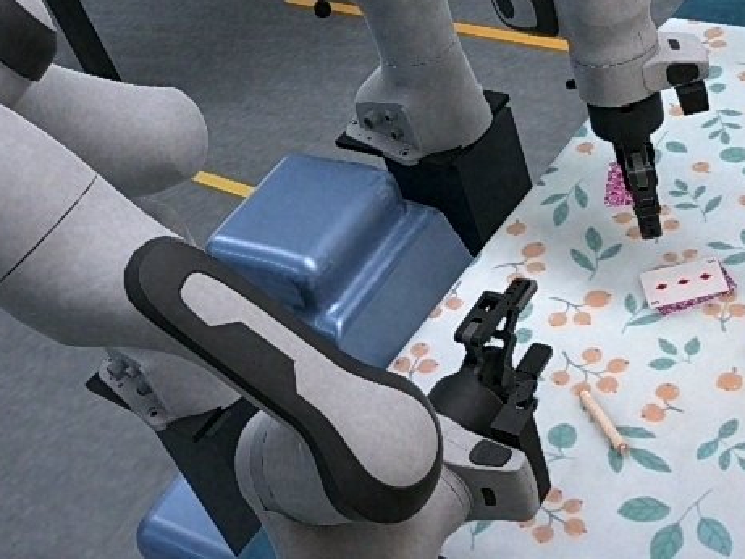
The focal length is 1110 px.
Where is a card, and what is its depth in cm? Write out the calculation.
Position in the image: (713, 280)
Endpoints: (644, 291), (722, 273)
Span in the image = √((722 - 644)² + (291 - 273)²) = 80 px
True span ≈ 8.6 cm
Distance = focal length · true span / span in the image = 1110 · 8.6 / 80 = 119.3 cm
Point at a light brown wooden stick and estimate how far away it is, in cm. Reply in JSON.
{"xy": [585, 395], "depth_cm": 112.8}
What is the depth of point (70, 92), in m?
1.010
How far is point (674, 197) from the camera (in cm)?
134.5
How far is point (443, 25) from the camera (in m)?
1.466
